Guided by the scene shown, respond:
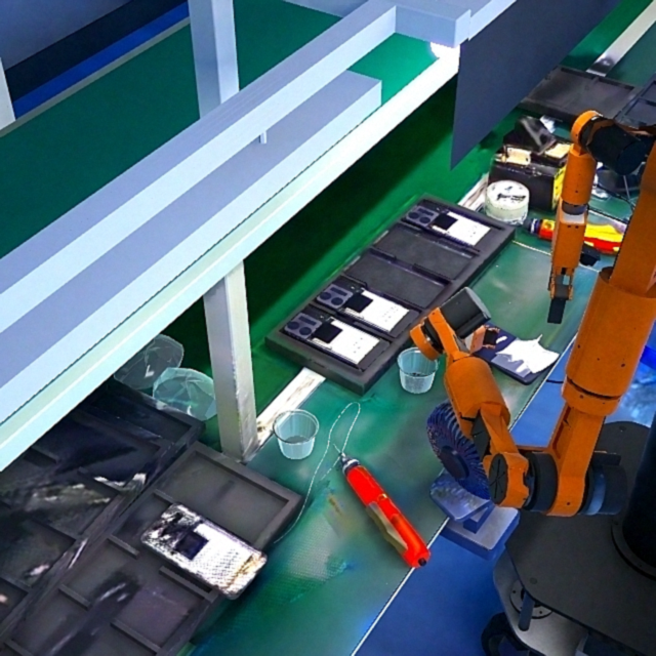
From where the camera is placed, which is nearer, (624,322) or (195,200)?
(195,200)

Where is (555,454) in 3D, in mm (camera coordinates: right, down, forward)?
(243, 135, 1097)

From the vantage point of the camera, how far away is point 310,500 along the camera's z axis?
1446 mm

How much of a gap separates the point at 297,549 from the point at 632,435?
85.3 cm

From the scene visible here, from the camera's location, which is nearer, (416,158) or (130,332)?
(130,332)

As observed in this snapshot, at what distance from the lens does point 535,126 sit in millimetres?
1944

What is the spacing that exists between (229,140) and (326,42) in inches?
6.15

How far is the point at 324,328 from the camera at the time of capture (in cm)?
167.9

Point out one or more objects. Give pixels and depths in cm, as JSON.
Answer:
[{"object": "phone", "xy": [441, 222], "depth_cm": 189.2}, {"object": "clear cup", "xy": [408, 361], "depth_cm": 161.8}, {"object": "black tray", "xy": [404, 272], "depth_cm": 180.0}]

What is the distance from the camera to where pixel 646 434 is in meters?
1.960

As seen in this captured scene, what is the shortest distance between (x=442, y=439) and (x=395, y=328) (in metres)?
0.339

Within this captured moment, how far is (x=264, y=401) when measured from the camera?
1.599m

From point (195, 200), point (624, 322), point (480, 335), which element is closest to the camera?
point (195, 200)

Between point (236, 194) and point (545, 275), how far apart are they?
43.65 inches

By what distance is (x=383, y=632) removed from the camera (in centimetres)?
209.2

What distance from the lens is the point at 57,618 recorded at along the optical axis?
4.241 feet

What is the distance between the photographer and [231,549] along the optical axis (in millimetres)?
1348

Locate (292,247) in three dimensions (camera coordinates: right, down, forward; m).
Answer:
(-0.065, -0.148, 1.888)
